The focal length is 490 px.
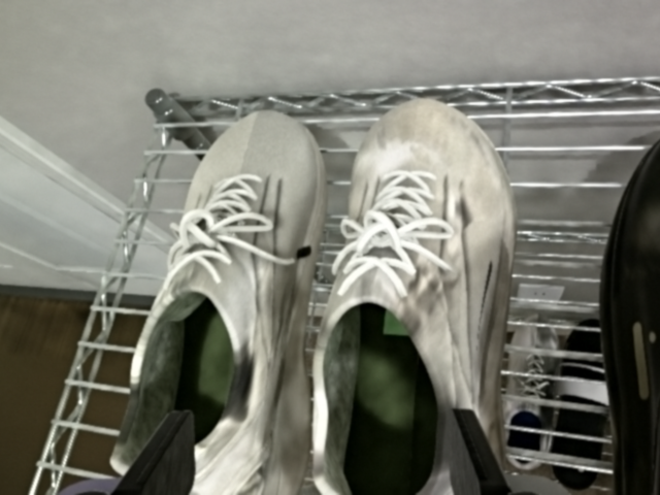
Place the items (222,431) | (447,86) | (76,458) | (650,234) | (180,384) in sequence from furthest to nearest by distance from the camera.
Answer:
(76,458)
(447,86)
(180,384)
(650,234)
(222,431)

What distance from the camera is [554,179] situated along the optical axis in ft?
1.757

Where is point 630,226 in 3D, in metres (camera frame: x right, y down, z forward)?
(0.178, -0.012, 0.283)

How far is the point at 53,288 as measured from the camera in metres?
1.552

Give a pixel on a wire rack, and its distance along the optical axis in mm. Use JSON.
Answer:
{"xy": [175, 120], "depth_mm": 484}

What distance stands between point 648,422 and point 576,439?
753 mm

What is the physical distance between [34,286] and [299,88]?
4.725 ft

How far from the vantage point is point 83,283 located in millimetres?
1418

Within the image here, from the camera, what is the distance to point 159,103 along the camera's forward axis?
0.464m

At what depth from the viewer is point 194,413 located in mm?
313

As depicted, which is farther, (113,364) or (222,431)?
(113,364)

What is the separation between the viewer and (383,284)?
23.2 cm

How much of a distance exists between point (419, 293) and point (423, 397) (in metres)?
0.081

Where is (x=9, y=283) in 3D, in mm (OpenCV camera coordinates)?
(-995, 111, 1580)

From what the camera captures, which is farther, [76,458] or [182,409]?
[76,458]

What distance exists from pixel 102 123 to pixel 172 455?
1.797 ft

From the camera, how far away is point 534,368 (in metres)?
0.889

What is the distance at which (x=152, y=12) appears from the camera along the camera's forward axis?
1.330 feet
